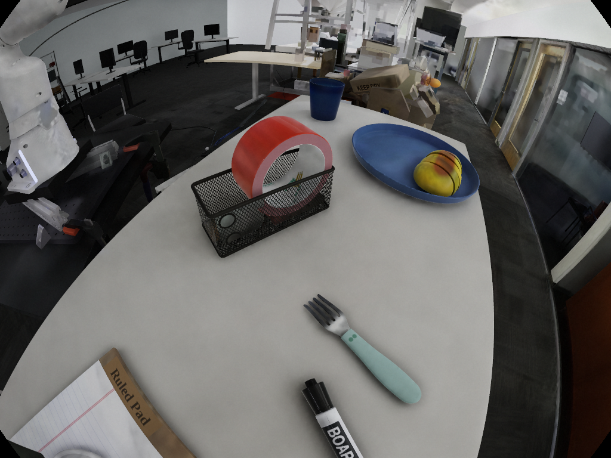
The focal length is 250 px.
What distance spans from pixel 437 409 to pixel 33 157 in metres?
0.68

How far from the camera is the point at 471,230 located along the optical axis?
31.4 cm

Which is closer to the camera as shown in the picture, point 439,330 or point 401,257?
point 439,330

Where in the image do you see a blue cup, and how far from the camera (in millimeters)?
(321, 104), 474 millimeters

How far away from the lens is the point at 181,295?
0.22m

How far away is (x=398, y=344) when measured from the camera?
8.00 inches

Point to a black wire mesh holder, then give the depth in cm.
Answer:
(247,202), 22.5 cm

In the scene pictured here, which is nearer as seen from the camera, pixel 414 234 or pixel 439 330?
pixel 439 330

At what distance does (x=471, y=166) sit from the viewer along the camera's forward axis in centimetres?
40.5

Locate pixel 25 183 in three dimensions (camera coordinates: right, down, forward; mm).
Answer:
(-561, -90, 271)

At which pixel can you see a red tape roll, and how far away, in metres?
[317,160], 0.274 metres

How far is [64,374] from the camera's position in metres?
0.14

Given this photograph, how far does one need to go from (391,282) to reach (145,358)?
0.25 m

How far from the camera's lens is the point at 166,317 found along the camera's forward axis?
0.663ft

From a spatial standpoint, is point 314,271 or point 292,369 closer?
point 292,369

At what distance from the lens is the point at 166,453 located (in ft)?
0.38

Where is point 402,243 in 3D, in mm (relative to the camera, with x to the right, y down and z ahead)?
(117, 17, 288)

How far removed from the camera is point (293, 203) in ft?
0.92

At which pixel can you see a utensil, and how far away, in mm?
(399,385), 168 mm

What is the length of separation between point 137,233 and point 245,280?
0.16 metres

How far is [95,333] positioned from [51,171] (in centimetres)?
36.5
